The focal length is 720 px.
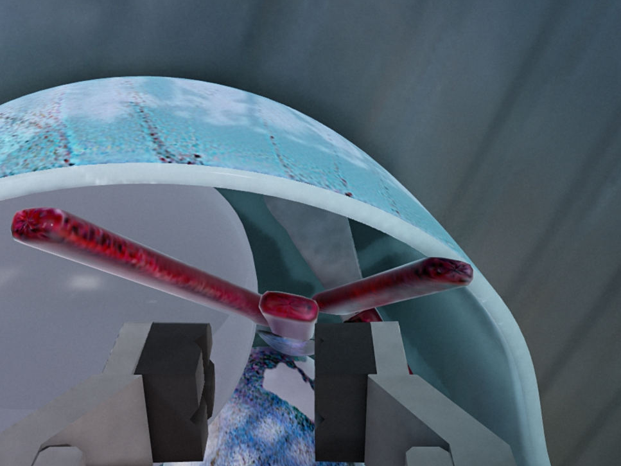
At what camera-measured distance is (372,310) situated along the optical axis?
0.225 metres

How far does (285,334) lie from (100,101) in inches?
3.02

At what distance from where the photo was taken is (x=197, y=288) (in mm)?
175

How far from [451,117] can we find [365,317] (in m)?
0.072

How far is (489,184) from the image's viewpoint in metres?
0.256

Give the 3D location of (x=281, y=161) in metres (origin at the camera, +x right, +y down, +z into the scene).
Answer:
(-0.006, -0.015, 0.154)

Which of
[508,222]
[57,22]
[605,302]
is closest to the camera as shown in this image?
[57,22]

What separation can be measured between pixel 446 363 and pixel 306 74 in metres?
0.107

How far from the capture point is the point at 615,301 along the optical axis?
0.986ft

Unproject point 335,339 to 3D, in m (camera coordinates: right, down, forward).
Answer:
(0.004, 0.017, 0.118)

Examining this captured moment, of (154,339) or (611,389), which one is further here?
(611,389)

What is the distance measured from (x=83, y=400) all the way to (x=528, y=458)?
0.152m

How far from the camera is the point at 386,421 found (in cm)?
10.7

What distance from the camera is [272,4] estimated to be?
208 mm

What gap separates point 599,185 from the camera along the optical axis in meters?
0.265

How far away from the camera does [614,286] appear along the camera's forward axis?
29.4cm

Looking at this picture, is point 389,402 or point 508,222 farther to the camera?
point 508,222
